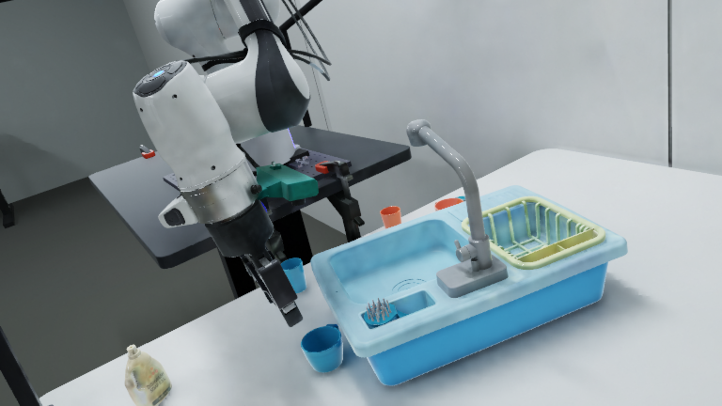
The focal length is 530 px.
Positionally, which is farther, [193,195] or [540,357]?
[540,357]

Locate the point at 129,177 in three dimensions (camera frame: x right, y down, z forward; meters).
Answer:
(-0.664, -0.074, 1.521)

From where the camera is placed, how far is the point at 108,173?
162.1 centimetres

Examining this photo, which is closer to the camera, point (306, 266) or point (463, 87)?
point (306, 266)

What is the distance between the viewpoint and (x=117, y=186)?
4.766ft

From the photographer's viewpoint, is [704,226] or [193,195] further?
[704,226]

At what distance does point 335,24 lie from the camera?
1953 mm

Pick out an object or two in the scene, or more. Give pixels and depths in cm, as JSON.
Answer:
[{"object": "light blue toy sink", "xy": [413, 267], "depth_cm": 86.3}, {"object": "small blue brush", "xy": [380, 317], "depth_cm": 65.5}, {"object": "yellow dish rack", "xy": [545, 256], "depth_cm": 71.5}, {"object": "blue mug", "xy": [316, 346], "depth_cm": 76.7}, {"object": "beige bottle", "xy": [157, 385], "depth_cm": 74.8}]

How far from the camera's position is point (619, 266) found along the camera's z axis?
0.813 meters

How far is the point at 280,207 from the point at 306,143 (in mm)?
420

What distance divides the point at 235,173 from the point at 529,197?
0.477 m

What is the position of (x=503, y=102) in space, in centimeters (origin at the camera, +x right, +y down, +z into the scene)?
(37.7, -26.5, 140.3)

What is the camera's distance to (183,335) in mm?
899

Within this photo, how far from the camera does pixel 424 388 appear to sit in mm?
668

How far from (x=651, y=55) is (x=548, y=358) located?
0.684 m

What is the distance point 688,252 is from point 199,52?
0.947m

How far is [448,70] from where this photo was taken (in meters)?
1.533

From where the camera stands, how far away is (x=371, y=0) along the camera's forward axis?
5.605 feet
